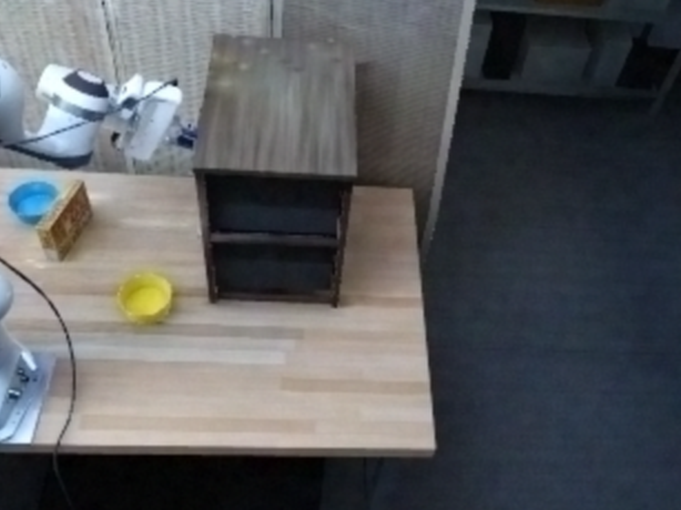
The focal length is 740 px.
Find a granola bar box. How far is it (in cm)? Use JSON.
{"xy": [72, 200], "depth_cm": 174.5}
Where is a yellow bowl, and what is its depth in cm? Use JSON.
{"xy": [147, 289], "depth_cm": 174.2}
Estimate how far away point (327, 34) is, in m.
1.716
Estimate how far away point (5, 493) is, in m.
2.176
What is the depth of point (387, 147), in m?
1.959
